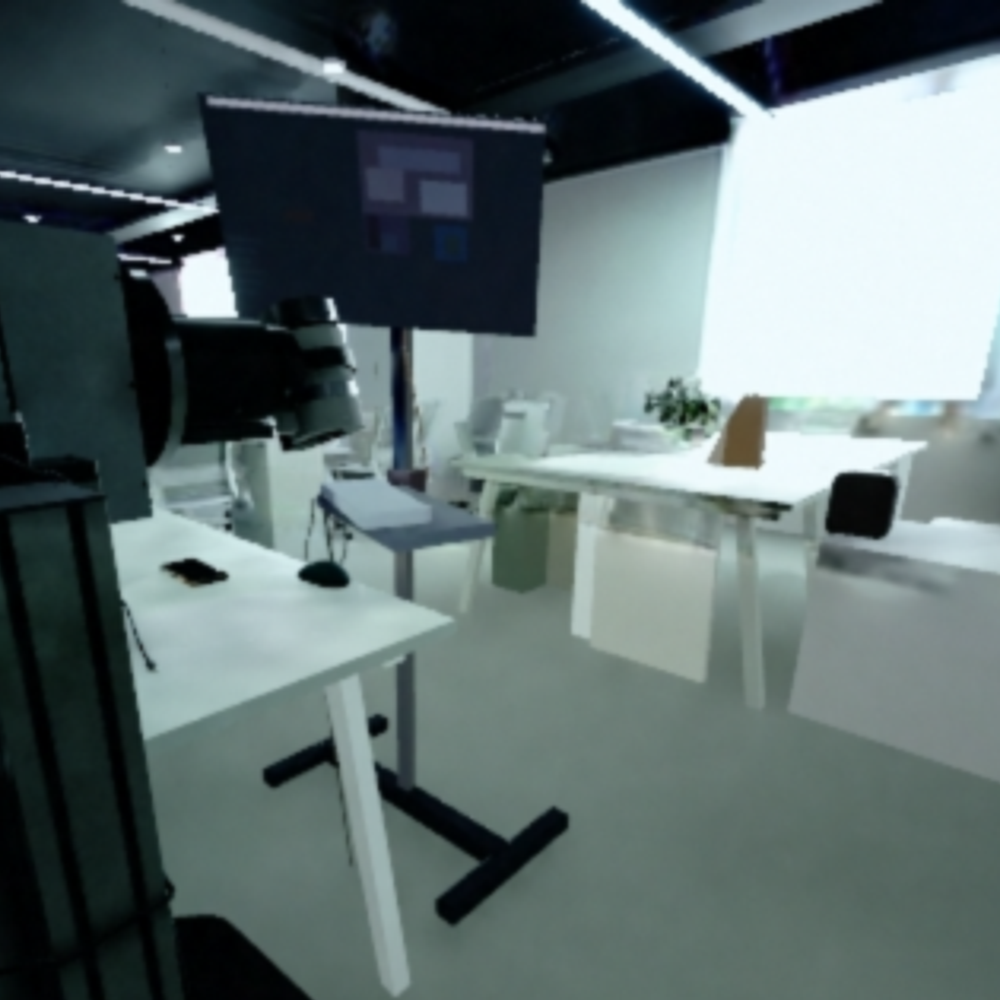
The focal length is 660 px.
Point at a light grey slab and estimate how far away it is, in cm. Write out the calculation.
Position in the image: (369, 496)
Edges: (334, 504), (422, 504)
Size in the image = 422 - 334 = 88 px
Physical size ≈ 16.4 cm
Depth = focal length * physical size / size in the image = 660 * 16.4 / 88 = 123.0 cm
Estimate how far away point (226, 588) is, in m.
1.18
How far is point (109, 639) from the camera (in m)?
0.43
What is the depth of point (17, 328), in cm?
53.4
